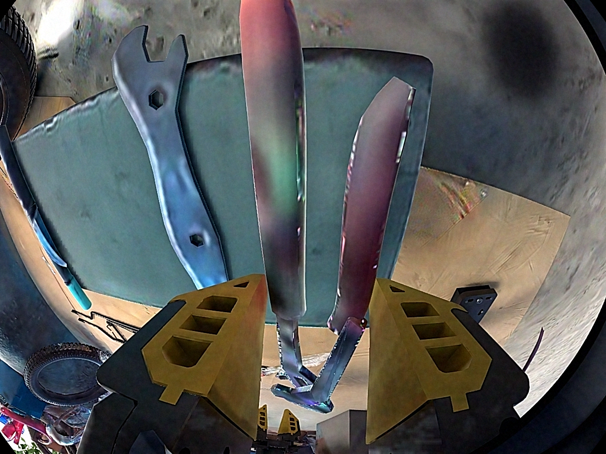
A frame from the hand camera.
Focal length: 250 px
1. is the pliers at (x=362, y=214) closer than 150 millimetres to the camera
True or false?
True
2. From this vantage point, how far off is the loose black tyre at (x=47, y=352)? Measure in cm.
44.8 centimetres
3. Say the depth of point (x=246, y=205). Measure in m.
0.138 metres
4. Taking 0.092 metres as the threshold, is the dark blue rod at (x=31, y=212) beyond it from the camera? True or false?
True
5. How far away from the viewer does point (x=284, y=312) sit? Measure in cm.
9.0 centimetres
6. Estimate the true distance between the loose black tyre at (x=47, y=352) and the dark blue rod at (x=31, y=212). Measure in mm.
785 millimetres
